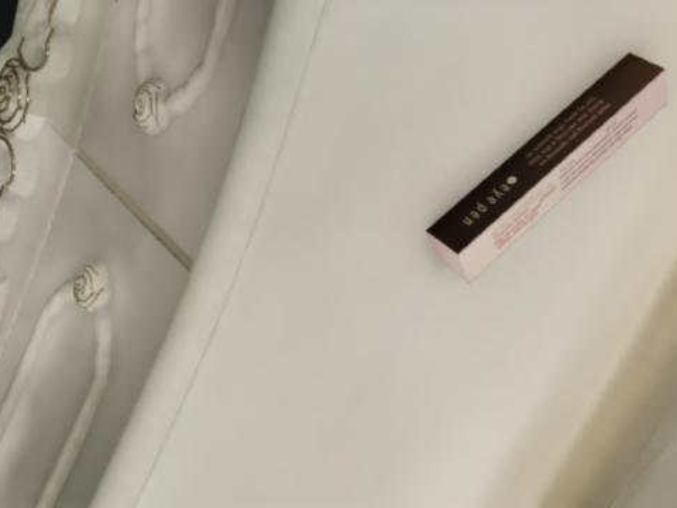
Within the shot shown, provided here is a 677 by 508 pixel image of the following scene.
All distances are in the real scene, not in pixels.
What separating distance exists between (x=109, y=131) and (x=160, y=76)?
0.045 m

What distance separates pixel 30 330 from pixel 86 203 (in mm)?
73

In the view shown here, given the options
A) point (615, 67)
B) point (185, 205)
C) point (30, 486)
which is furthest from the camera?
point (30, 486)

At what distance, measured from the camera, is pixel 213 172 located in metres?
0.355

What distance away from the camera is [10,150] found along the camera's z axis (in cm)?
45.8

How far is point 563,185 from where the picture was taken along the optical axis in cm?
39.0

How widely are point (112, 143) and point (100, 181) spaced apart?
0.018 metres

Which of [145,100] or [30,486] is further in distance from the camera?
[30,486]

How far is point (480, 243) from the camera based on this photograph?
37.4 cm

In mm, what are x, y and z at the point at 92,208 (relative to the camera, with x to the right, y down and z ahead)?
(-110, -20, 420)

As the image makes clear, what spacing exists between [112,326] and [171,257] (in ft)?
0.166

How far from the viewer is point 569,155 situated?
38.1 centimetres

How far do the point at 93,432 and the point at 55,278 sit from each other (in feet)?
0.258

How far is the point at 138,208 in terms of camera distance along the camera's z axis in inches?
15.57

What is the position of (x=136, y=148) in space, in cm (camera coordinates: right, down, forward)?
(-8.5, -4.4, 39.6)

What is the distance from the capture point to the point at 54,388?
43.0 cm

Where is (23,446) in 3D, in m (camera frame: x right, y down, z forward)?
(-0.147, 0.090, 0.441)

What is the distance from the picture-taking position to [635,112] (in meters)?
0.395

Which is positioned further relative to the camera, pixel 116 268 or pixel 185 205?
pixel 116 268

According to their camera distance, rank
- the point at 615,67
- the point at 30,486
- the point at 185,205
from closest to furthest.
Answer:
the point at 185,205
the point at 615,67
the point at 30,486

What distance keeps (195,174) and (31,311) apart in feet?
0.455

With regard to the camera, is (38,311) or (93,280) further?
(38,311)

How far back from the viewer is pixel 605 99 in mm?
393
